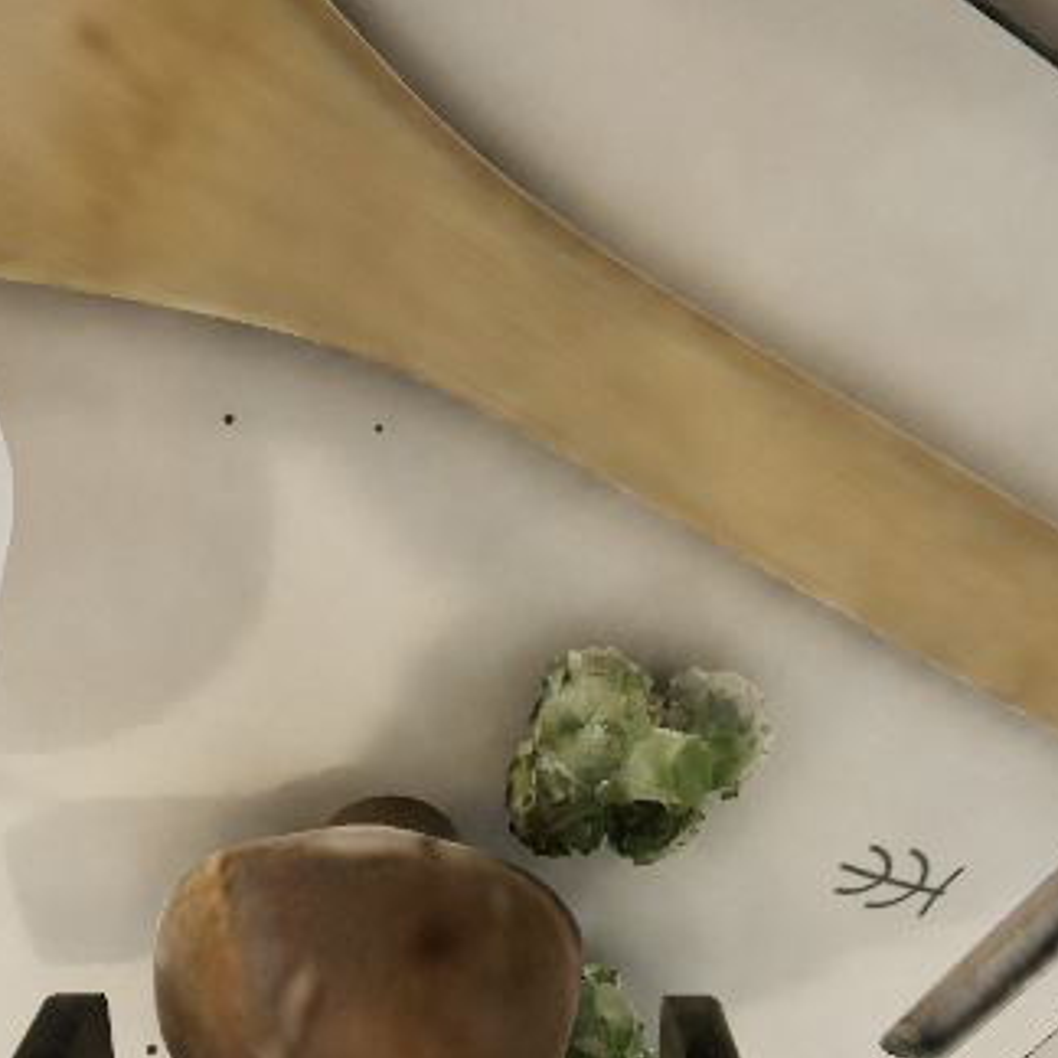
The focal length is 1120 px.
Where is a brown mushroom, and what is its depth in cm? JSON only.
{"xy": [393, 942], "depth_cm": 13.3}
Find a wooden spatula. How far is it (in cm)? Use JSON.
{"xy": [478, 285], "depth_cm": 12.1}
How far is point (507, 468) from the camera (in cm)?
14.1
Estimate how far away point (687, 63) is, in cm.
11.9
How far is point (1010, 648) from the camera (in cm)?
15.8
